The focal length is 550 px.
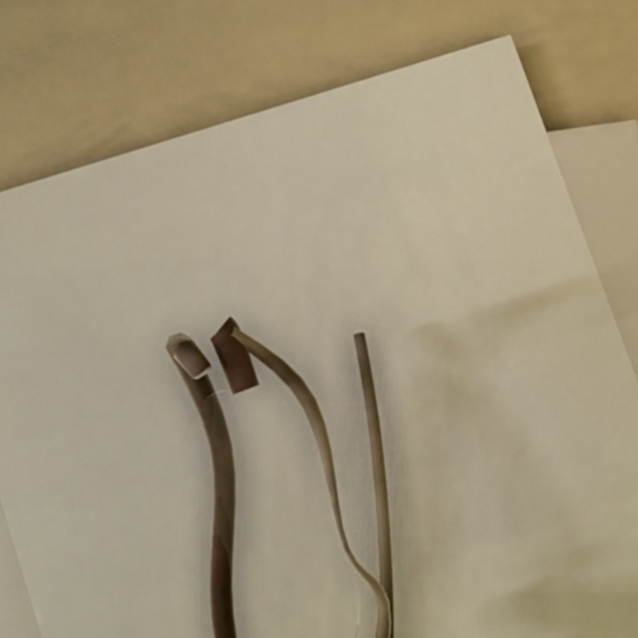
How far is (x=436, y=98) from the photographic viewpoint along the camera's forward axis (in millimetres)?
120

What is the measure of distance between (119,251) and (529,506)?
104mm

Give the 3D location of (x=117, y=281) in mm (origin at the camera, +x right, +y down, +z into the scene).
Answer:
(-42, -8, 122)

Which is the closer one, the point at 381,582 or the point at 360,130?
the point at 381,582

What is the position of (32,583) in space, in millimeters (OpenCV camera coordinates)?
(-58, 53, 121)

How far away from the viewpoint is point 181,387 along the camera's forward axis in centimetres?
12.1

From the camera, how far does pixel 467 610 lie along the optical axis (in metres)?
0.116

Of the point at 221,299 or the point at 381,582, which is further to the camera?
the point at 221,299

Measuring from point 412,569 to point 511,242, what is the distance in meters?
0.074

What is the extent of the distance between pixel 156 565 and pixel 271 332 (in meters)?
0.053

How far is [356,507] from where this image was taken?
0.388 feet

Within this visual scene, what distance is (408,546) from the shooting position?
0.385 ft

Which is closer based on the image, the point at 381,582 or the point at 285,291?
the point at 381,582

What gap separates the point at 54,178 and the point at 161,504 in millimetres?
73

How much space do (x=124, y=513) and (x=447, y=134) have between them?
10.6cm

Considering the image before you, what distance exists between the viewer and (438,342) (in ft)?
0.389

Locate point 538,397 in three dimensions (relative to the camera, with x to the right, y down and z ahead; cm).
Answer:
(4.8, 1.7, 11.7)

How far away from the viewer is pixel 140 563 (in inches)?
4.73

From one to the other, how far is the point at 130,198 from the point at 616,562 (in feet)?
0.430

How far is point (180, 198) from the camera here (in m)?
0.122

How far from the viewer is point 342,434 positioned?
119 millimetres
